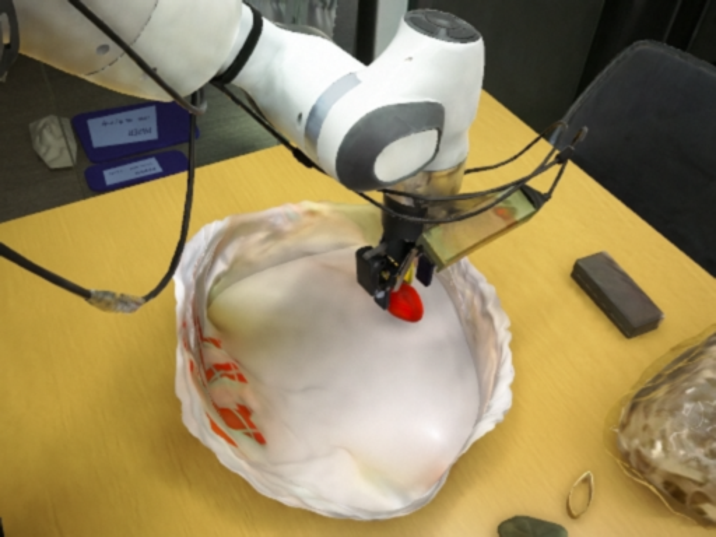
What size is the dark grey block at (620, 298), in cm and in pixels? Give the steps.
Actual span ≈ 12.7 cm
Edges: (583, 257), (649, 331)
Span in pixels = √((649 - 583)² + (331 - 257)²) = 99 px
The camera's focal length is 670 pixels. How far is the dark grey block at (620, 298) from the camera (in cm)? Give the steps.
Distance from the camera = focal length · actual span / span in pixels = 670 · 12.7 / 99 = 85.9 cm
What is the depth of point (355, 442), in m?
0.723
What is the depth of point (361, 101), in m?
0.541
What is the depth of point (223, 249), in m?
0.830
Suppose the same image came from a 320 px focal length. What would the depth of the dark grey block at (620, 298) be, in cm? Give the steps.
Distance from the camera = focal length · actual span / span in pixels = 320 · 12.7 / 99 = 41.1 cm
